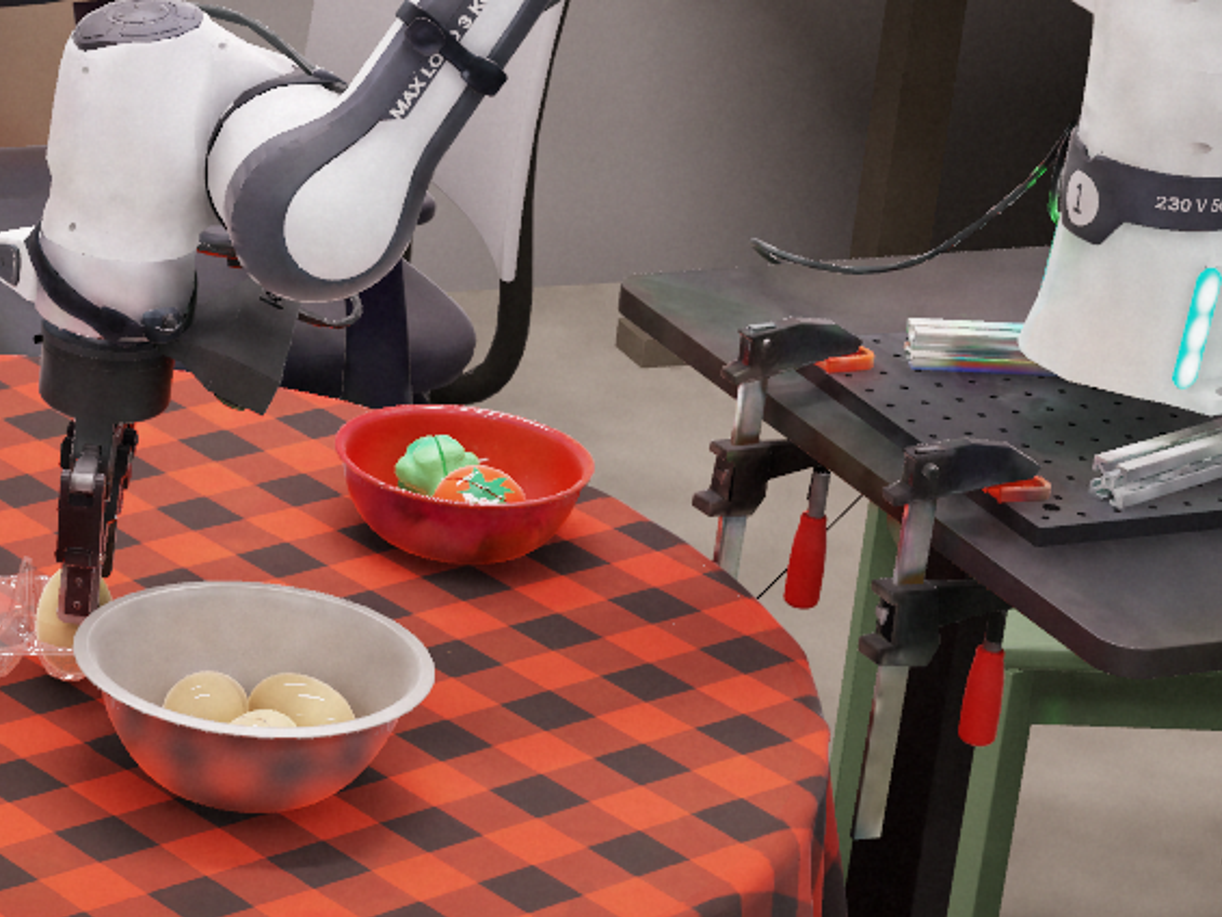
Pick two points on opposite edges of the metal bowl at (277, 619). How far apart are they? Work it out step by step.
True size ~ 17.5 cm
Opposite edges: (103, 697), (426, 697)
Apparent size = 426 - 103 = 323 px
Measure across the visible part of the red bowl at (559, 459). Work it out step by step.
True size ~ 14.6 cm
Opposite edges: (348, 484), (586, 484)
Apparent size = 586 - 348 = 238 px
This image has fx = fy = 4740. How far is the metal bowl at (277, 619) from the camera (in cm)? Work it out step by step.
Distance from the camera = focal length * true size / apparent size = 4740 * 17.5 / 323 = 256.8 cm
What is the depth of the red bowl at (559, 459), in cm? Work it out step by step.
Distance from the camera = focal length * true size / apparent size = 4740 * 14.6 / 238 = 290.8 cm
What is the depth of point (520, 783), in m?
2.646
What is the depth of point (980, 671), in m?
2.856
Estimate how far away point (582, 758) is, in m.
2.685
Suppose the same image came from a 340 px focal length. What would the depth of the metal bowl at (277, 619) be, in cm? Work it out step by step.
Distance from the camera = focal length * true size / apparent size = 340 * 17.5 / 323 = 18.4 cm
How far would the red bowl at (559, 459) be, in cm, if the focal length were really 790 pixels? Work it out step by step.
Distance from the camera = focal length * true size / apparent size = 790 * 14.6 / 238 = 48.5 cm
